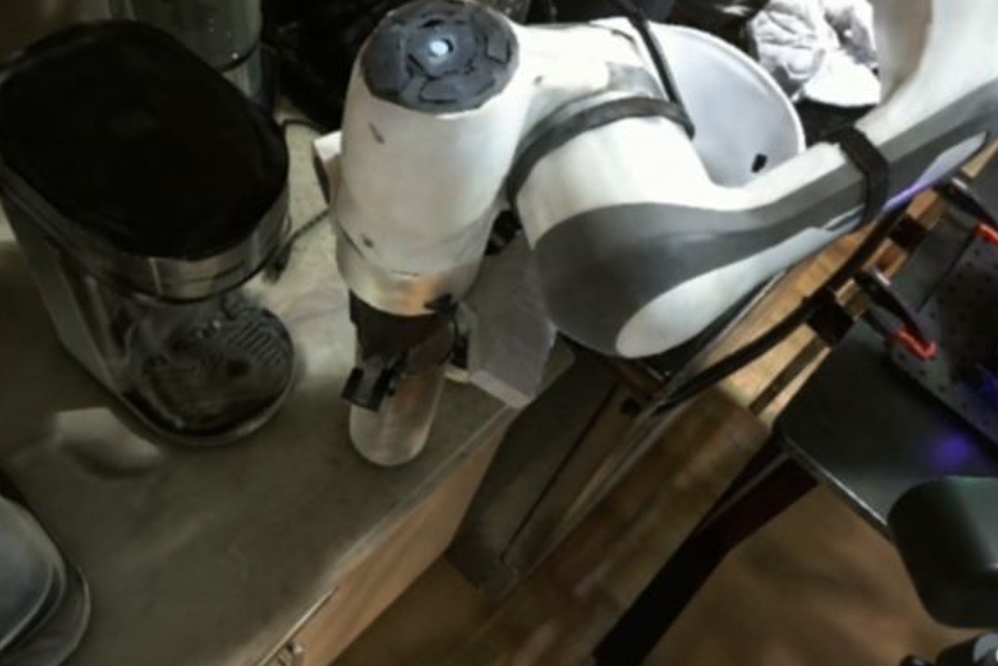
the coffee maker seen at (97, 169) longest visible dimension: 37.0 cm
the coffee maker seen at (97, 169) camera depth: 61.2 cm
